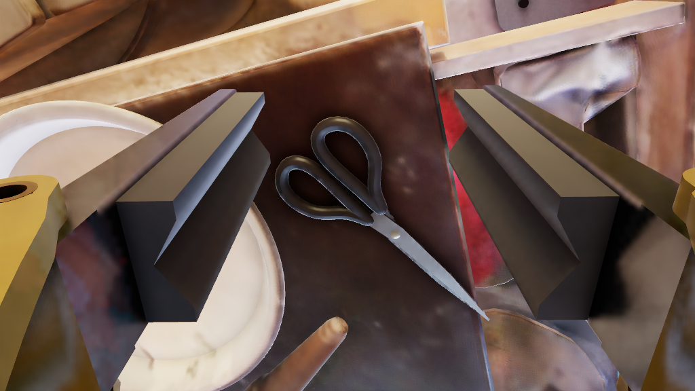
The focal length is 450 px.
Give the depth of the point at column 132, row 291 relative to the camera. Its depth is about 6.3 cm.
What is the Euclidean distance between the scissors at column 353, row 205 and the wooden rolling pin at column 301, row 370? Just about 13.3 cm.
camera to the scissors at column 353, row 205 distance pls Approximately 29.6 cm.
please estimate depth for the point at column 315, row 370 The depth is 33.3 cm.
